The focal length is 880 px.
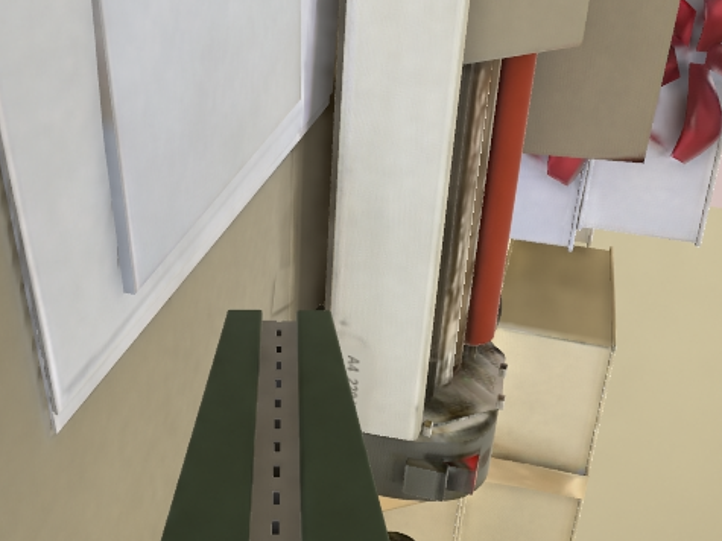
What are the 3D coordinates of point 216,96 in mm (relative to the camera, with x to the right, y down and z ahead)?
(-44, -53, 266)

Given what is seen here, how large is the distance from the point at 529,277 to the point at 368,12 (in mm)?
430

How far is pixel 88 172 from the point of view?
205 millimetres

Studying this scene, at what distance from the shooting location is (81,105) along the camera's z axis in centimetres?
19.6

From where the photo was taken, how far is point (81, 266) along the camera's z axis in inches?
8.25

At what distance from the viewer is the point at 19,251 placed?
7.38 inches

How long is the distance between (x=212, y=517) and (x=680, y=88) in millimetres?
502

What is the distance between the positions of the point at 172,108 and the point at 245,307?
13.0 cm

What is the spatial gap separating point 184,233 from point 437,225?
0.142 m

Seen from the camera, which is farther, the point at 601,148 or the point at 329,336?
the point at 601,148

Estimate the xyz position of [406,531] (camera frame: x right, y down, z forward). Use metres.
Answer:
(0.037, 0.215, 0.734)

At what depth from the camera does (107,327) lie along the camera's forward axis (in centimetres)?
22.8

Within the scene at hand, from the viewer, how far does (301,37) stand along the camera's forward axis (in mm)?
349

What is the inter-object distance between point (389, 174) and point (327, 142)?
80 mm

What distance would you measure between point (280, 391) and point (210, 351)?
223mm

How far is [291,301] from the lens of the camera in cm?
41.9

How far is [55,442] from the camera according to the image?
0.218m

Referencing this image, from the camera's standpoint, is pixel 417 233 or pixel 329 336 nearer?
pixel 329 336

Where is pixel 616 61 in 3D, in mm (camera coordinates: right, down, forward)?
(128, -105, 458)

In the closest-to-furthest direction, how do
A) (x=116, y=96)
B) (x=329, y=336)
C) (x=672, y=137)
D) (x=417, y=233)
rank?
(x=329, y=336) < (x=116, y=96) < (x=417, y=233) < (x=672, y=137)

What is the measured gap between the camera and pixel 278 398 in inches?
3.97

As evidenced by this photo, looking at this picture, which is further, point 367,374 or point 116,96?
point 367,374

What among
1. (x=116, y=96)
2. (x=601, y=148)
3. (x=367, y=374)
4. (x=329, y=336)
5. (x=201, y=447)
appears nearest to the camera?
(x=201, y=447)
